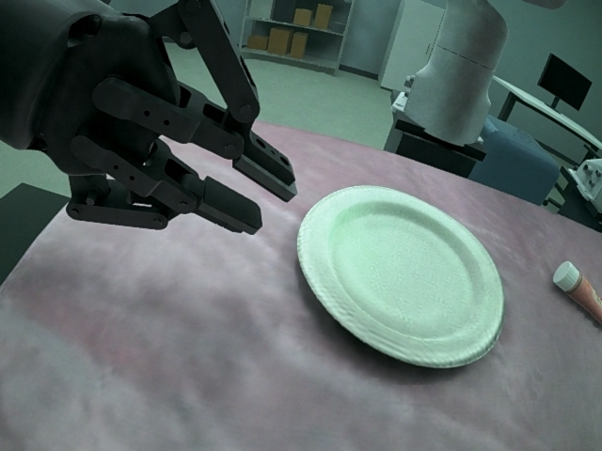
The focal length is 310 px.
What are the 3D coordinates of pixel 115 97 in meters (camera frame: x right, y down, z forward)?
(-0.070, -0.048, 0.095)

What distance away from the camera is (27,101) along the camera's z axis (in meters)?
0.07

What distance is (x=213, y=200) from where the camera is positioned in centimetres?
15.2

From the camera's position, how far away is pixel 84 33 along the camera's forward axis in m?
0.08

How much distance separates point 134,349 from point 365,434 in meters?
0.14

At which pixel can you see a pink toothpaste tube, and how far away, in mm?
(586, 300), 233 mm

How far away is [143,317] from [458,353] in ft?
0.66

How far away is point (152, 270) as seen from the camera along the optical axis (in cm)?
19.5

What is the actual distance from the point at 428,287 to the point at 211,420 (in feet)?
0.60

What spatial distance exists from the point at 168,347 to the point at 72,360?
0.204ft

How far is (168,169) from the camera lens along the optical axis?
0.15 m

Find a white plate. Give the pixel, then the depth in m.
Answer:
(395, 241), 0.263 m

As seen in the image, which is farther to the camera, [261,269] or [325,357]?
[261,269]

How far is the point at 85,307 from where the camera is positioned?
0.527 ft

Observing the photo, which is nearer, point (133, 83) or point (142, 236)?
point (133, 83)

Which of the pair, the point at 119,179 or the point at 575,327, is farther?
the point at 575,327

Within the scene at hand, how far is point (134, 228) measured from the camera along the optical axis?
218 millimetres

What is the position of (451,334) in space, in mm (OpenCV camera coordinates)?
(107, 78, 194)

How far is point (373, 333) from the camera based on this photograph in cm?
17.5
